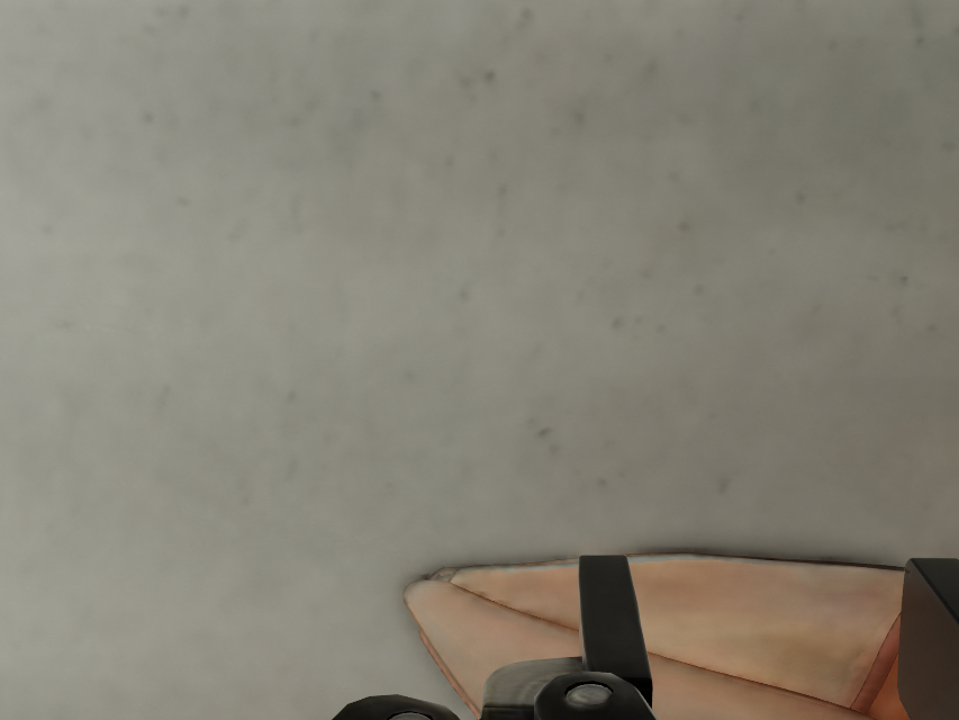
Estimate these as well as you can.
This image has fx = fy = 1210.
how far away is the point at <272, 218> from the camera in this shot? Estimated at 28.8 centimeters.
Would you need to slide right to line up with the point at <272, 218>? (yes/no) No.
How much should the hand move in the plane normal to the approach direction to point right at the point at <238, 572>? It's 11.3 centimeters left and 6.5 centimeters down.
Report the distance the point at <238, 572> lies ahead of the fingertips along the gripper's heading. Roughly 15.3 centimeters.
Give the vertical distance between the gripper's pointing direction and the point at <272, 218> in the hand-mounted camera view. 3.9 centimeters up in the tool frame.
